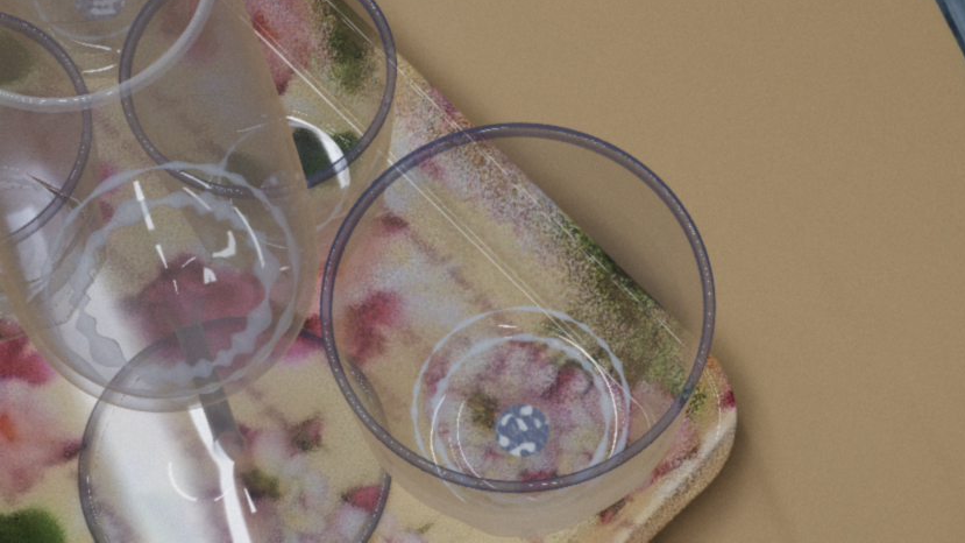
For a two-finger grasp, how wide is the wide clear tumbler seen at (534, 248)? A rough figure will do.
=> 3 inches.
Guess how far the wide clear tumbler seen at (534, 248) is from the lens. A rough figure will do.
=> 24 inches.
